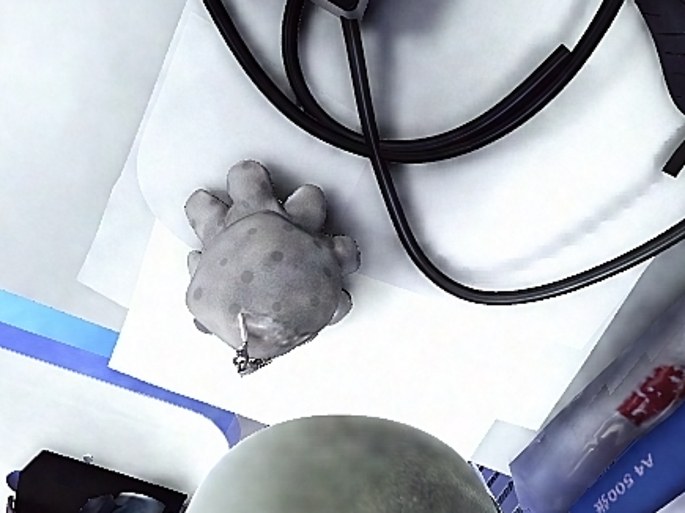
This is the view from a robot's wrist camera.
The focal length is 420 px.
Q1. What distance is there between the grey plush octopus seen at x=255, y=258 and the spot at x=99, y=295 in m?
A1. 0.124

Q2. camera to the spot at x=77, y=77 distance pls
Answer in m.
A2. 0.199

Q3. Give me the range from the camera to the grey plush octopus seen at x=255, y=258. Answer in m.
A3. 0.157

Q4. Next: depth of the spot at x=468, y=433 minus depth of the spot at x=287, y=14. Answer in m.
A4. 0.067

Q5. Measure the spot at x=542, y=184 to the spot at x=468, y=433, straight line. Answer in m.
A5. 0.148

